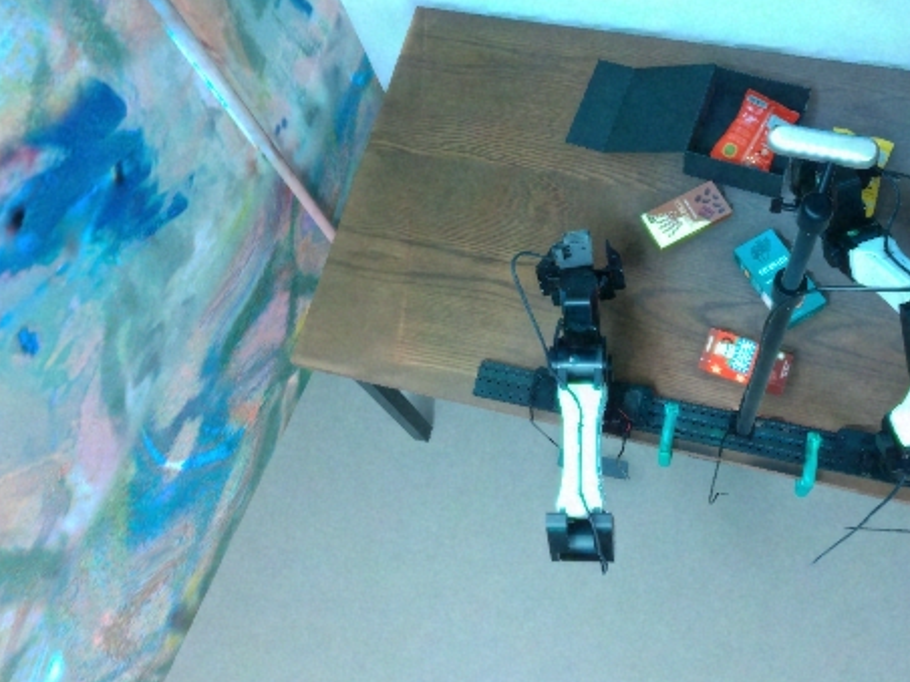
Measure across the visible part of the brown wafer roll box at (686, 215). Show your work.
Actual span ~ 14.9 cm
Edges: (650, 234), (722, 197)
Span in the image = sqrt((722 - 650)**2 + (234 - 197)**2) = 81 px
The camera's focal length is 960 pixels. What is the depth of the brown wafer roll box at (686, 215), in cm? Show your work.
Distance = focal length * actual span / span in the image = 960 * 14.9 / 81 = 176.6 cm
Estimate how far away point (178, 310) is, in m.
1.872
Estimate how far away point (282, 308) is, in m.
2.267
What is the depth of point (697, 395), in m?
1.628
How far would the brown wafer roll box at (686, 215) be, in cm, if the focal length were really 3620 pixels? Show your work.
Distance = focal length * actual span / span in the image = 3620 * 14.9 / 81 = 665.9 cm
